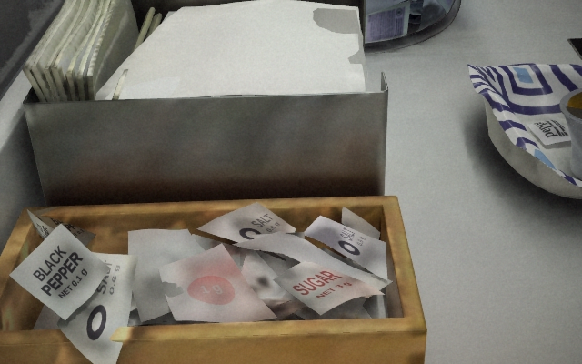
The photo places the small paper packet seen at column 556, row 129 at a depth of 20.3 inches.
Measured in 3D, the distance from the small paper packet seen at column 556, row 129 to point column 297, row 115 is 9.5 inches.
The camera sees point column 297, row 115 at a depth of 13.7 inches.
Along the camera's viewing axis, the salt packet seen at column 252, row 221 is 13.8 inches out.
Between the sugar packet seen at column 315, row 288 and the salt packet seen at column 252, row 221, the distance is 2.0 inches.
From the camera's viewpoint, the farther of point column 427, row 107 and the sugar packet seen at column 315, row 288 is point column 427, row 107.
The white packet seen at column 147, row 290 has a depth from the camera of 12.5 inches.
